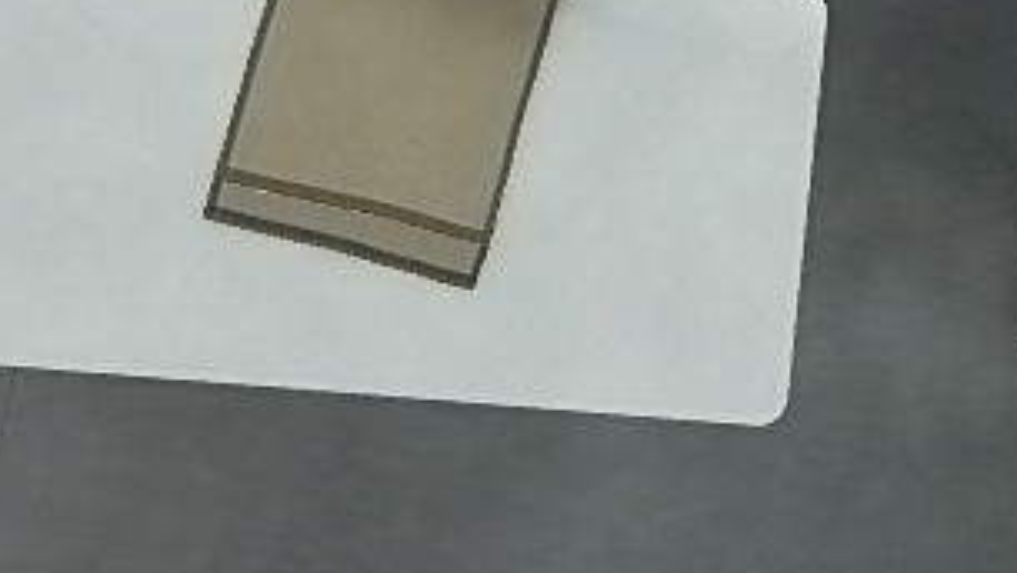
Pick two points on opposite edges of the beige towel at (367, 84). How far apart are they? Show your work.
Real size ~ 33.2 cm
Opposite edges: (250, 51), (519, 127)
Apparent size = sqrt((519 - 250)**2 + (127 - 51)**2) = 280 px
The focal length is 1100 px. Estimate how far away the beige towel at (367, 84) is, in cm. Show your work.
Distance from the camera = focal length * real size / apparent size = 1100 * 33.2 / 280 = 130.4 cm
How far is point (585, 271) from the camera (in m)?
1.406
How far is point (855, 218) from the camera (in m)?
2.355
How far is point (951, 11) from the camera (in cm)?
243.1
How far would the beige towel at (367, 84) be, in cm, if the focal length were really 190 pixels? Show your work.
Distance from the camera = focal length * real size / apparent size = 190 * 33.2 / 280 = 22.5 cm
